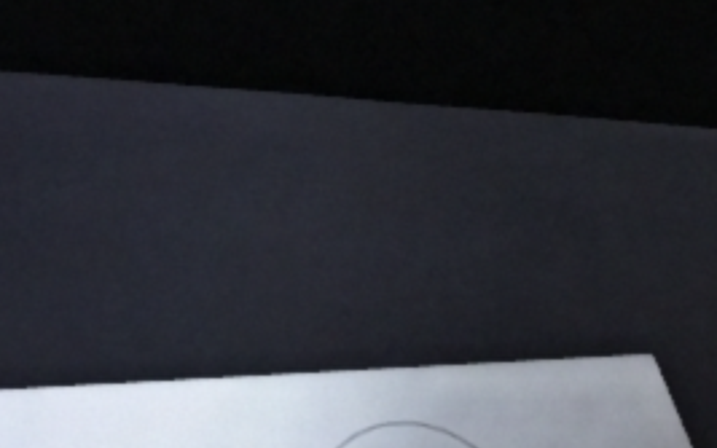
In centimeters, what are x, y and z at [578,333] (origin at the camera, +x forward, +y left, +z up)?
(20.8, -7.3, -4.1)

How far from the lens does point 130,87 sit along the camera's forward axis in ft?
0.793

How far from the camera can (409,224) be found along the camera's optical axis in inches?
8.81

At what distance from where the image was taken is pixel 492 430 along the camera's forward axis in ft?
0.568

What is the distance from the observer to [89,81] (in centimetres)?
23.9

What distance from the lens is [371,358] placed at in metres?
0.186

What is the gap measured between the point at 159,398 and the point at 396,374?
0.077 meters

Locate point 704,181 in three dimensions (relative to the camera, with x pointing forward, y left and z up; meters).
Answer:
(0.264, -0.132, 0.012)

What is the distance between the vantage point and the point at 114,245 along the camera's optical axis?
192 millimetres

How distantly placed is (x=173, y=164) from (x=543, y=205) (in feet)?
0.488

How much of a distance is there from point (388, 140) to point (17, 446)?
18.5 cm

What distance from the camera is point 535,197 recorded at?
243 millimetres

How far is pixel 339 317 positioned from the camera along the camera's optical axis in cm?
19.3

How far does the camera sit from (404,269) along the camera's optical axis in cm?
21.1

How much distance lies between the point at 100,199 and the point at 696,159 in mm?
245

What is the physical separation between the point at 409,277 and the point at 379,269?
0.036ft

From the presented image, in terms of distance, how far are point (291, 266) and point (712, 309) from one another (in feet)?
0.495

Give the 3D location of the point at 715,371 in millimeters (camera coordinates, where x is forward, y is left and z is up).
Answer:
(210, -116, -53)
